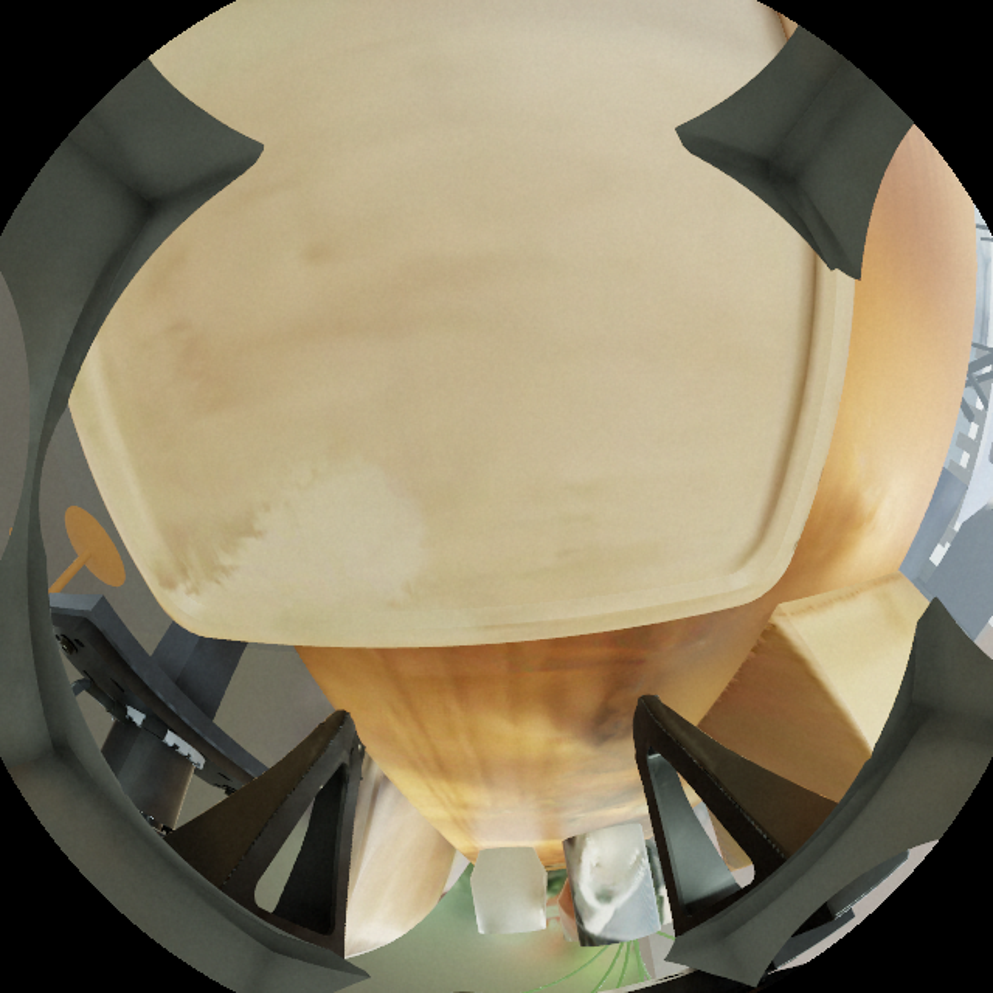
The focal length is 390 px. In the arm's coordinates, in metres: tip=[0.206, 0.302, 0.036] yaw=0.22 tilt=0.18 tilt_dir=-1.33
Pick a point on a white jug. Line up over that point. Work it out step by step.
White jug: at (508, 908)
Where the gripper would land: (490, 636)
Offset right in the image ~ 0.000 m
Offset up in the image ~ -0.431 m
Image right, in the arm's axes = (cos(yaw), sin(yaw)) = (cos(0.22), sin(0.22)) = (0.976, 0.218)
Image up, in the arm's axes = (-sin(yaw), cos(yaw)) = (-0.218, 0.976)
Move = offset right * image right + offset up * image up = 0.000 * (0.976, 0.218) + (-0.431) * (-0.218, 0.976) = (0.094, -0.421) m
Goal = tip + move = (0.206, 0.302) + (0.094, -0.421) = (0.300, -0.119) m
Length of the move = sqrt(0.094**2 + (-0.421)**2) = 0.431 m
Lined up already (within 0.02 m)? 0.431 >= 0.02, so no
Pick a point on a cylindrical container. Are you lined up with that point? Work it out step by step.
Cylindrical container: at (608, 882)
Where the gripper would land: (490, 636)
Offset right in the image ~ 0.109 m
Offset up in the image ~ -0.390 m
Image right, in the arm's axes = (cos(yaw), sin(yaw)) = (cos(0.22), sin(0.22)) = (0.976, 0.218)
Image up, in the arm's axes = (-sin(yaw), cos(yaw)) = (-0.218, 0.976)
Move = offset right * image right + offset up * image up = 0.109 * (0.976, 0.218) + (-0.390) * (-0.218, 0.976) = (0.191, -0.357) m
Goal = tip + move = (0.206, 0.302) + (0.191, -0.357) = (0.397, -0.055) m
Length of the move = sqrt(0.191**2 + (-0.357)**2) = 0.405 m
Lined up (within 0.02 m)? 0.405 >= 0.02, so no
